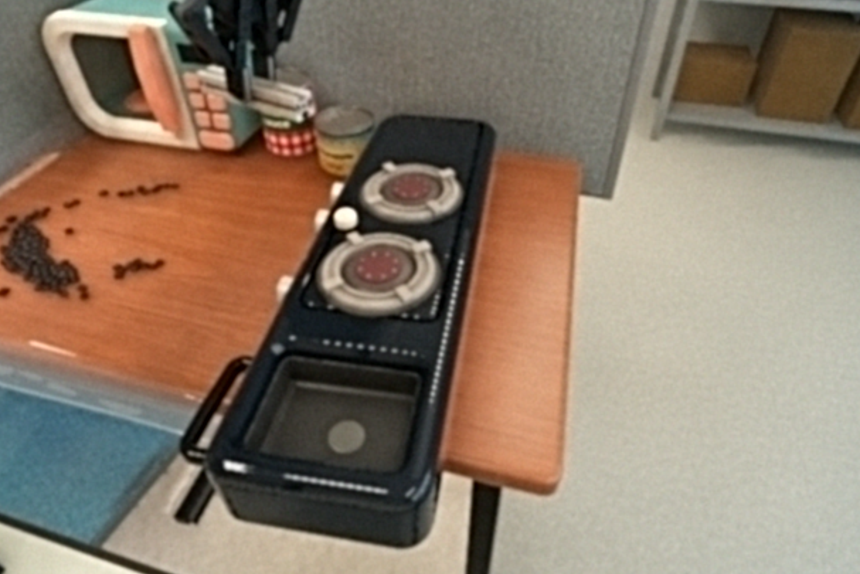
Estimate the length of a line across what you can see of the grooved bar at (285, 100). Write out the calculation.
Physical size ≈ 5.8 cm
Edges: (252, 92), (313, 108)
Size in the image = √((313 - 252)² + (108 - 92)²) = 63 px
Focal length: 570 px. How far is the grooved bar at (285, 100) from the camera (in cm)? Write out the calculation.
Depth = focal length × physical size / size in the image = 570 × 5.8 / 63 = 52.5 cm
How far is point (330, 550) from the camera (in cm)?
104.3
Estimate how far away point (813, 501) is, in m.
1.11
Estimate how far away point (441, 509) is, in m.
1.10
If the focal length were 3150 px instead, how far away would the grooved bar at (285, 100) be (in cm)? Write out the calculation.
Depth = focal length × physical size / size in the image = 3150 × 5.8 / 63 = 290.0 cm
